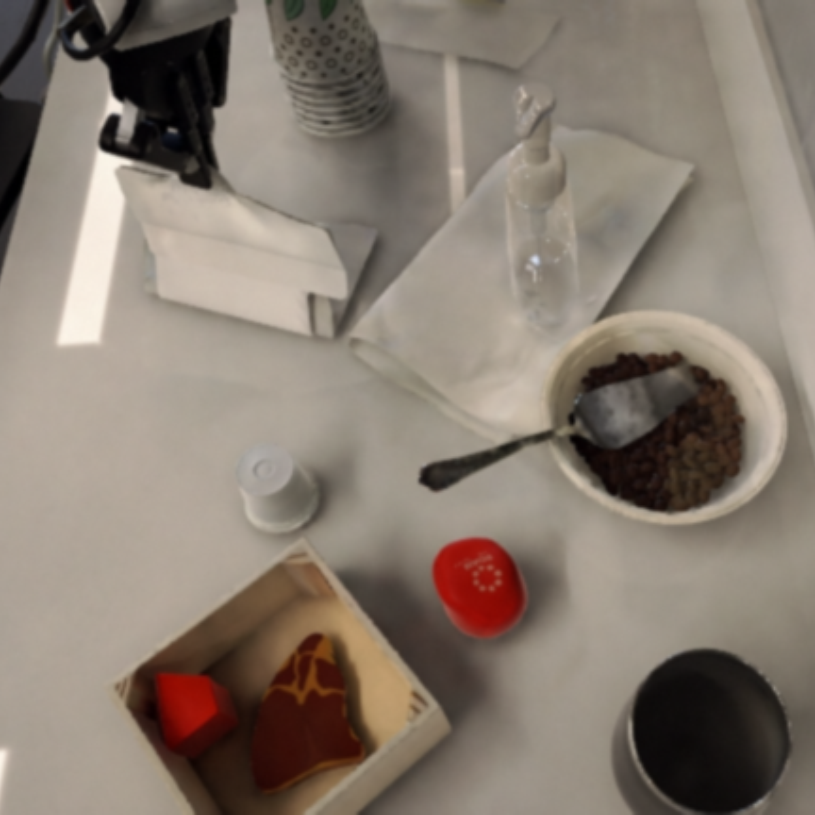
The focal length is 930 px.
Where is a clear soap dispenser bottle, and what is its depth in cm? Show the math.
Location: (534, 234)
Edge pixels: (507, 252), (577, 248)
Size in pixels = sqrt((577 - 507)^2 + (252 - 248)^2) = 70 px
Physical size: about 4.9 cm
Distance = focal length * physical size / size in pixels = 930 * 4.9 / 70 = 65.1 cm
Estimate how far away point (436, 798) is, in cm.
53.8
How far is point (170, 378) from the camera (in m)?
0.682
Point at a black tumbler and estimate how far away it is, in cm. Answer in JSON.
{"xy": [715, 749], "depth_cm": 54.4}
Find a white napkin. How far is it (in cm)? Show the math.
Location: (312, 289)
Edge pixels: (132, 210), (350, 295)
Size in pixels = sqrt((350 - 132)^2 + (295 - 210)^2) = 234 px
Physical size: about 17.4 cm
Distance = focal length * physical size / size in pixels = 930 * 17.4 / 234 = 69.2 cm
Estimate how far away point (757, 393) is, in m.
0.618
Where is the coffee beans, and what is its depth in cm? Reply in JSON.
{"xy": [717, 425], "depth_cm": 62.5}
